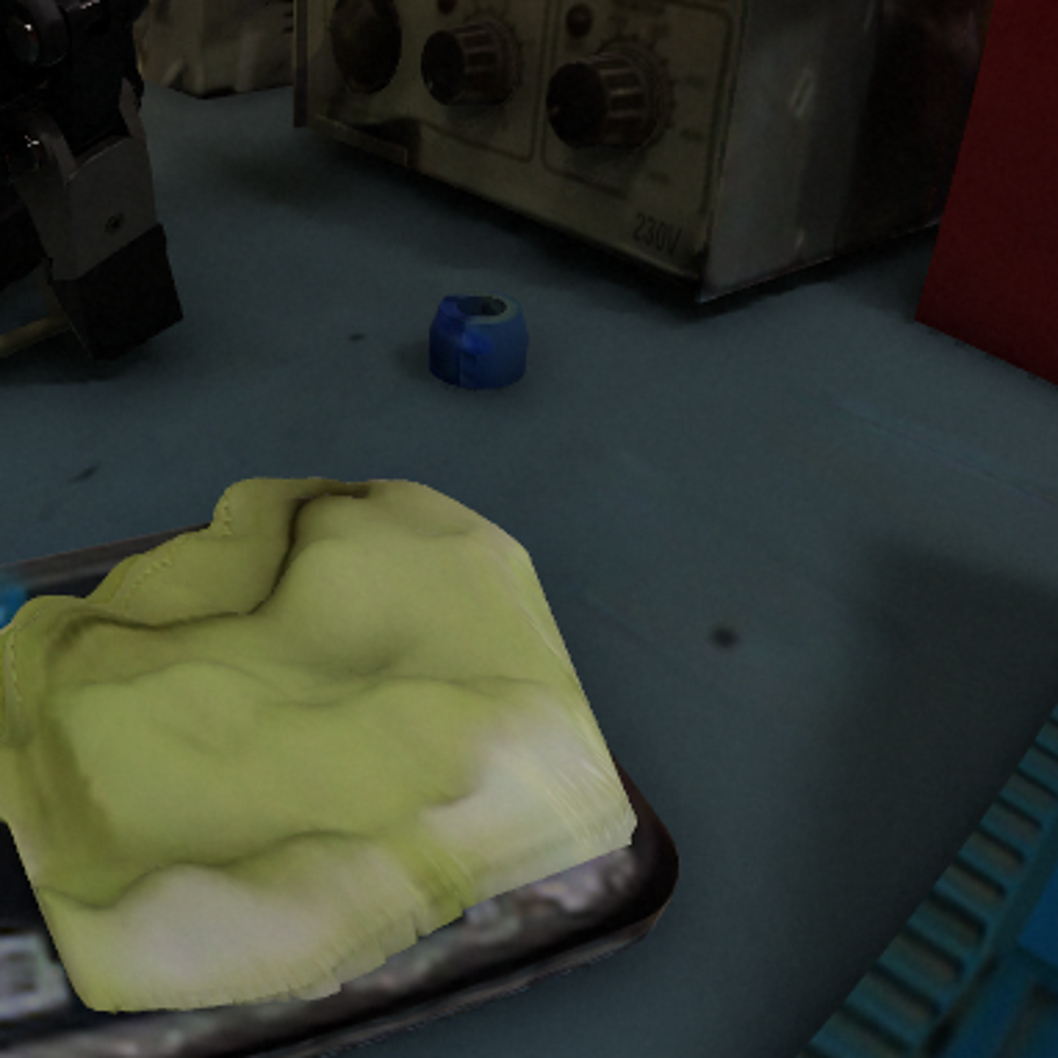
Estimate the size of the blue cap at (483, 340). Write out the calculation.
Actual size ≈ 2.0 cm
Opposite edges: (429, 340), (528, 340)
Size in the image = 528 - 429 = 99 px
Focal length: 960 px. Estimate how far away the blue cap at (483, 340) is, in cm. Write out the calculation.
Distance = focal length · actual size / size in the image = 960 · 2.0 / 99 = 19.4 cm
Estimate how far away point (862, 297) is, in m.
0.257
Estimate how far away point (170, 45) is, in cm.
39.7
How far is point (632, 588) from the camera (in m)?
0.148
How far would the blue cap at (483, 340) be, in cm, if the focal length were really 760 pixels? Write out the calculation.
Distance = focal length · actual size / size in the image = 760 · 2.0 / 99 = 15.4 cm
